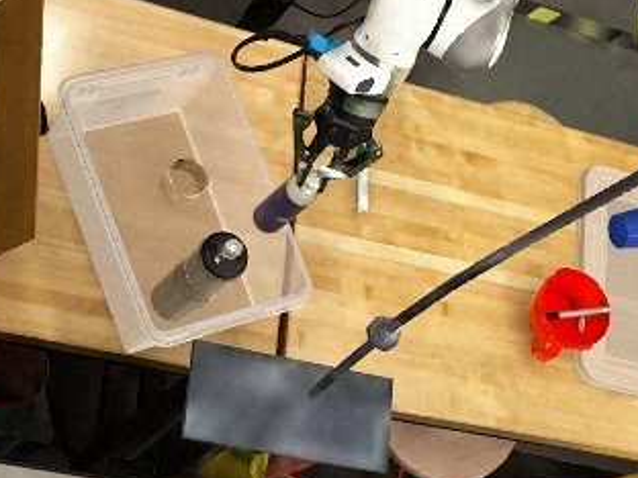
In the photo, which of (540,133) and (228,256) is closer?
(228,256)

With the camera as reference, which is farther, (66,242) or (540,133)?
(540,133)

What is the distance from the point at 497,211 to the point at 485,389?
325 mm

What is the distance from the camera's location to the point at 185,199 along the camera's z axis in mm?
2361

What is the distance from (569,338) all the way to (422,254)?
30.4 cm

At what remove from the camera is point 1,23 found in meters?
2.224

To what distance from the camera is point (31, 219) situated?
205.0 cm

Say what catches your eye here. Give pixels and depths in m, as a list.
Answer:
- blue plastic cup (636, 223): 2.664 m

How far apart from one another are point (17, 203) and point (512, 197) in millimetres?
942

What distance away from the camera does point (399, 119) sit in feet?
8.593

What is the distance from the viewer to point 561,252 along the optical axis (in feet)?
8.762

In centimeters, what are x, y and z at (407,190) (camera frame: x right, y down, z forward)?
(15.1, -8.1, 257.9)

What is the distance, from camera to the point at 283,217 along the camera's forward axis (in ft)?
7.123

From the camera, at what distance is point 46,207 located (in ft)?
7.565

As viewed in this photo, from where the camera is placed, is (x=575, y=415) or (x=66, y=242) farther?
(x=575, y=415)

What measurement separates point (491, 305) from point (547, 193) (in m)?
0.258

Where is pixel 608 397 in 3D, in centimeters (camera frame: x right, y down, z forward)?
(50.1, 27.5, 261.3)

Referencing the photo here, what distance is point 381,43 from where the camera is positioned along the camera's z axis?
1962mm
